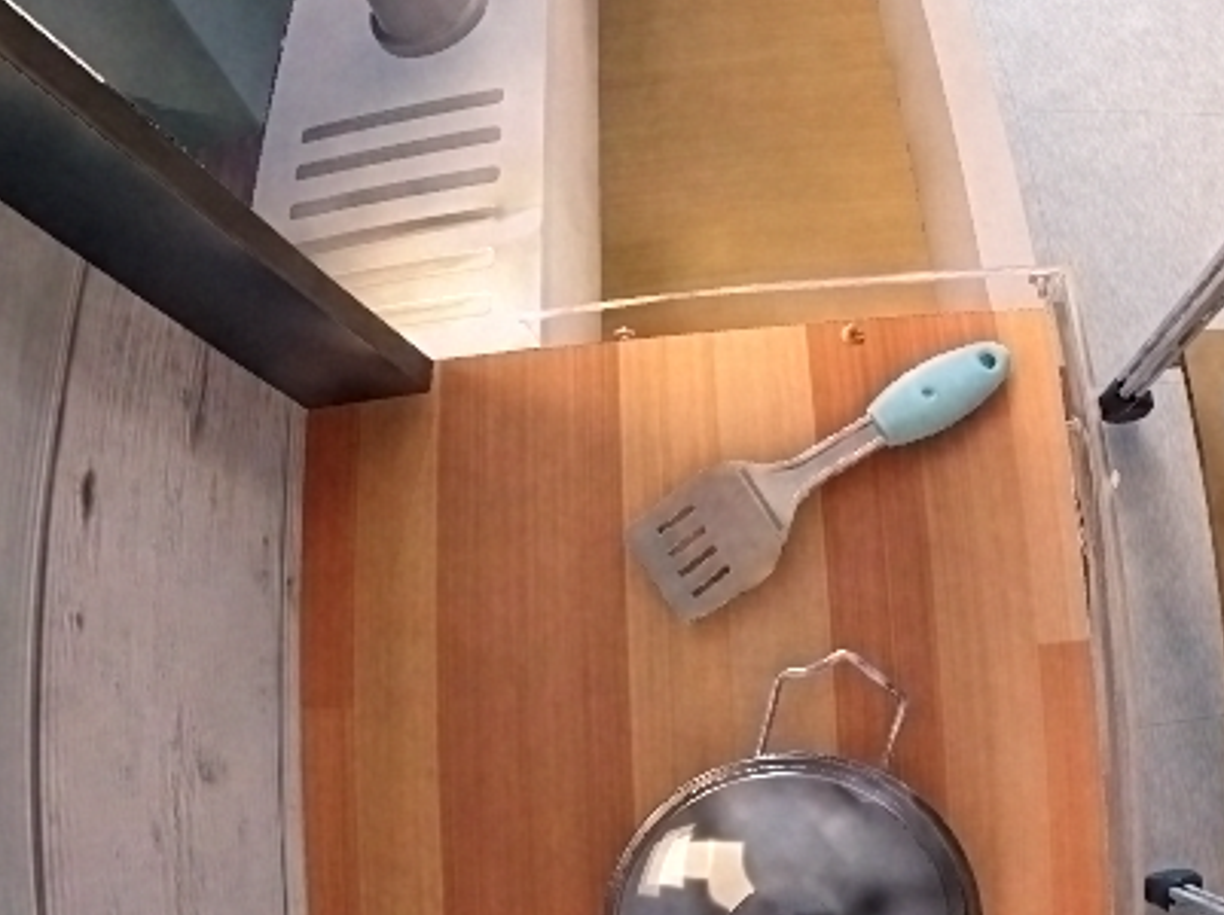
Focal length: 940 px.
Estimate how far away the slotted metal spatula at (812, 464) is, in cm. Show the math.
Real size ~ 11.7 cm
Endpoints: (656, 582), (973, 344)
Apparent size = sqrt((973 - 656)**2 + (582 - 344)**2) = 396 px
Distance = focal length * real size / apparent size = 940 * 11.7 / 396 = 27.8 cm
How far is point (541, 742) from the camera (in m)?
0.267
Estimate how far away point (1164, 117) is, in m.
0.837
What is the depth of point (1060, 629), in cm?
25.2
